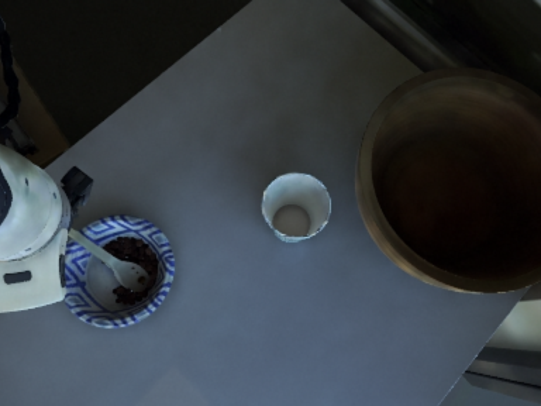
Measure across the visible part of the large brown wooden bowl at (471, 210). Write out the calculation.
Real span ≈ 30.2 cm
Edges: (471, 67), (471, 292)
Span in pixels = 292 - 67 = 225 px
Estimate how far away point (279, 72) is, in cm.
76.6
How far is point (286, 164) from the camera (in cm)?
72.5
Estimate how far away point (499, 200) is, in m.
0.706
